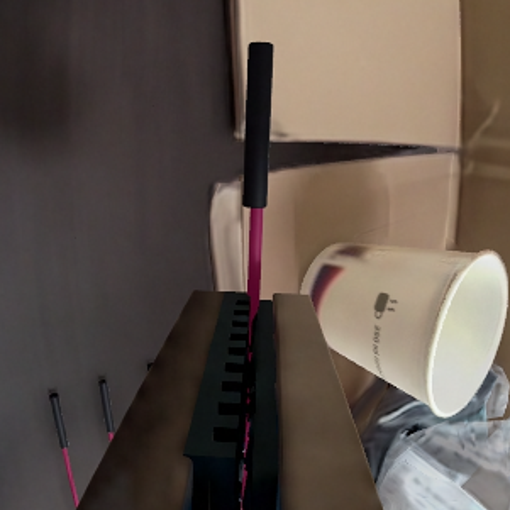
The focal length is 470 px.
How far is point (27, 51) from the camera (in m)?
0.12
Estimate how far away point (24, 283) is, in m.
0.14
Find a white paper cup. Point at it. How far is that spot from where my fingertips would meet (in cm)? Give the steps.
Where the fingertips would meet: at (248, 362), depth: about 7.6 cm
White paper cup: at (412, 309), depth: about 18.1 cm
Ahead = object depth - fingertip depth = 18.1 - 7.6 = 10.5 cm
Right of the fingertips: about 6.2 cm
Down from the fingertips: about -0.3 cm
Distance = sqrt(ahead^2 + right^2 + down^2) = sqrt(10.5^2 + 6.2^2 + (-0.3)^2) = 12.2 cm
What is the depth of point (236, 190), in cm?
19.7
